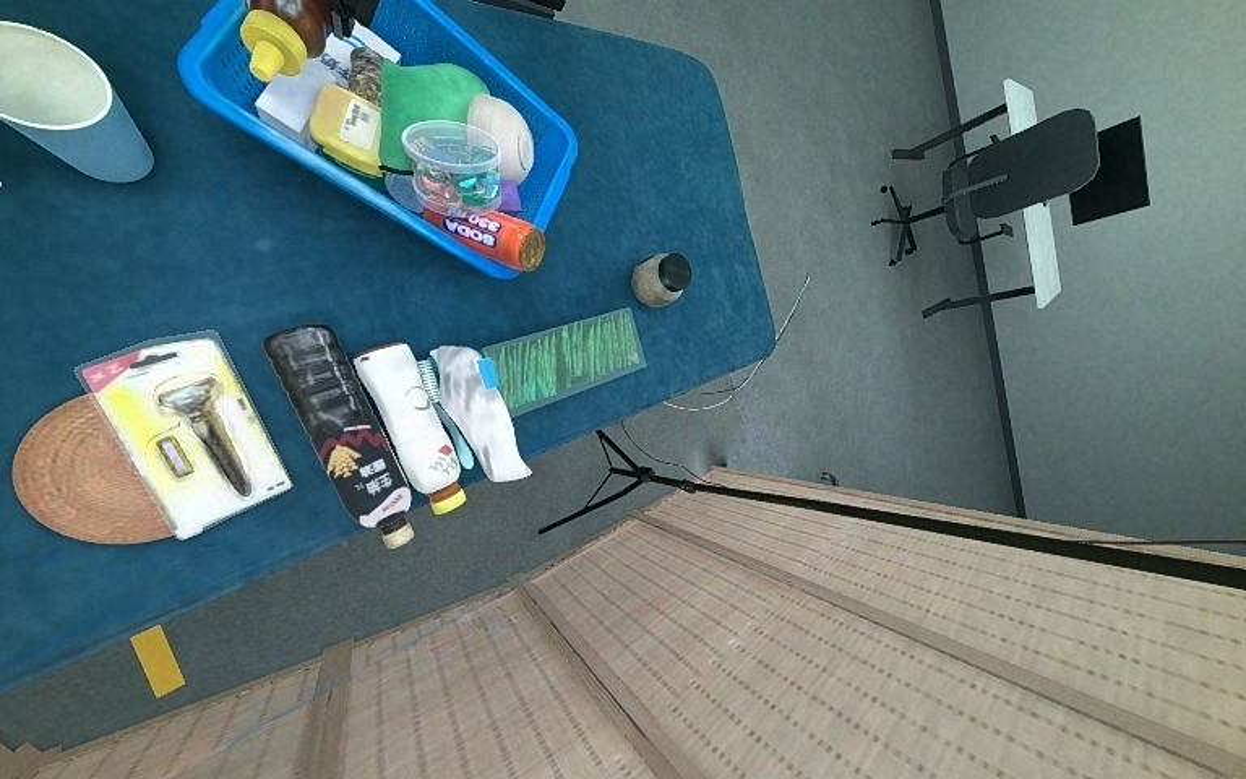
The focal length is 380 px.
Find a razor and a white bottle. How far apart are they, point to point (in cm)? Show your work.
Razor: at (195, 416), depth: about 40.0 cm
White bottle: at (419, 437), depth: about 47.4 cm
Gap in the image plane: about 19.7 cm
Depth gap = 47.4 - 40.0 = 7.4 cm
Distance = sqrt(gap in the image plane^2 + depth gap^2) = sqrt(19.7^2 + 7.4^2) = 21.0 cm
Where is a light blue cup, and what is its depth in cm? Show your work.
Position in the image: (77, 93)
Opposite edges: (42, 147), (95, 65)
Span in pixels = sqrt((95 - 42)^2 + (147 - 65)^2) = 98 px
Physical span: about 8.5 cm
Depth = focal length * physical span / span in pixels = 380 * 8.5 / 98 = 33.0 cm
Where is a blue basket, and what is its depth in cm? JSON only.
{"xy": [214, 47], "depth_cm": 36.0}
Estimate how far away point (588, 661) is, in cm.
89.1
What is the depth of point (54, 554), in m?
0.358
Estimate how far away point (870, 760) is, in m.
0.582
